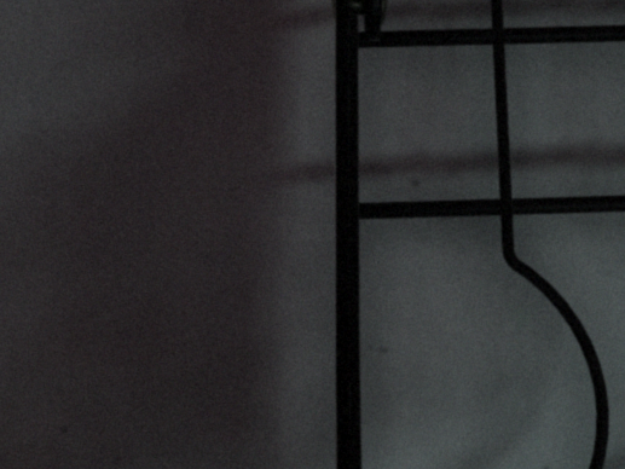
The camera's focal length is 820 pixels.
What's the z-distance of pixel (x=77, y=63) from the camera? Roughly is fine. Looks like 20 centimetres.
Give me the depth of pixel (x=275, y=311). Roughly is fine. Somewhere near 19 centimetres.
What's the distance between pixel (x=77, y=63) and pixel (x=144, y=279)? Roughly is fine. Approximately 6 centimetres.
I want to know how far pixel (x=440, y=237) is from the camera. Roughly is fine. Roughly 19 centimetres.
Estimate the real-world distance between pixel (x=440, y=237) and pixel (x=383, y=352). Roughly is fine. That's roughly 3 centimetres.
